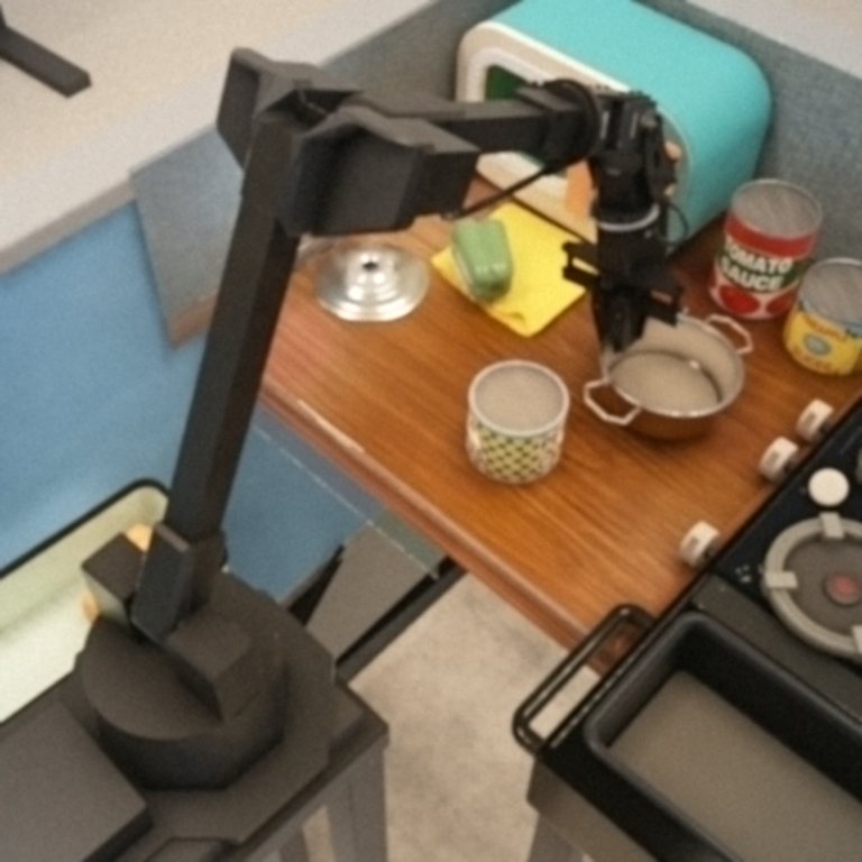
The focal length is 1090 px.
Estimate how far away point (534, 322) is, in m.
0.827
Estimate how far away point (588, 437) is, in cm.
76.5
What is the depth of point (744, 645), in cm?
63.3
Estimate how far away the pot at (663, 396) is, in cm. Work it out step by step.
Actual span ≈ 9.8 cm
Edge pixels: (600, 345), (737, 394)
Span in the image = √((737 − 600)² + (394 − 345)²) = 145 px
Depth = focal length × actual span ÷ span in the image = 1090 × 9.8 ÷ 145 = 73.7 cm
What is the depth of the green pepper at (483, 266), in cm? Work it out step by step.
Actual span ≈ 5.9 cm
Edge pixels: (475, 223), (490, 298)
Span in the image = √((490 − 475)² + (298 − 223)²) = 76 px
Depth = focal length × actual span ÷ span in the image = 1090 × 5.9 ÷ 76 = 84.6 cm
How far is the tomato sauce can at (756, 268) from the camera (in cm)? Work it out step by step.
Actual span ≈ 10.4 cm
Edge pixels: (740, 317), (785, 184)
Span in the image = √((785 − 740)² + (317 − 184)²) = 140 px
Depth = focal length × actual span ÷ span in the image = 1090 × 10.4 ÷ 140 = 81.0 cm
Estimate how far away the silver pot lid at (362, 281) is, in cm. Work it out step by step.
Actual span ≈ 9.2 cm
Edge pixels: (312, 281), (428, 281)
Span in the image = 428 − 312 = 116 px
Depth = focal length × actual span ÷ span in the image = 1090 × 9.2 ÷ 116 = 86.4 cm
